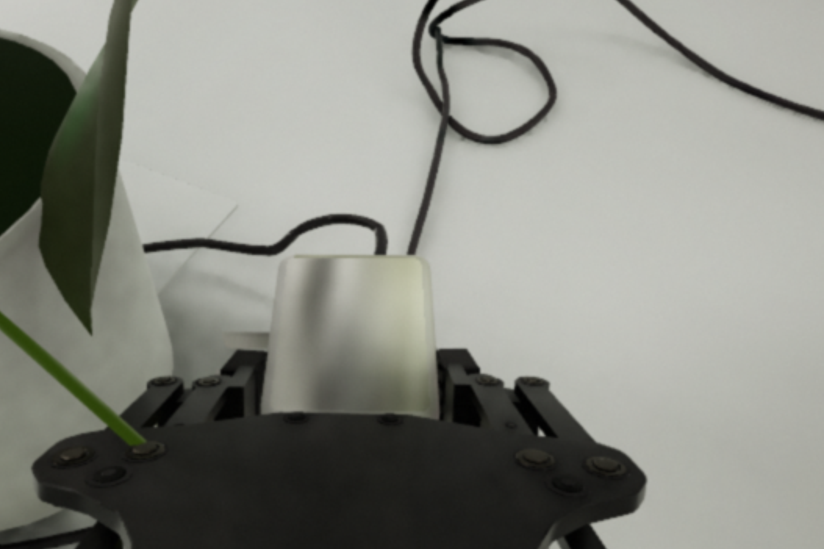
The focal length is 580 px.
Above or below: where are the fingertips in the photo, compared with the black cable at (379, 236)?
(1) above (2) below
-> (2)
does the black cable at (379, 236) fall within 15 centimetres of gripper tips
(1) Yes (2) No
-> (1)
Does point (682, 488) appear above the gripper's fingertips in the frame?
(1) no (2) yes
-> (1)
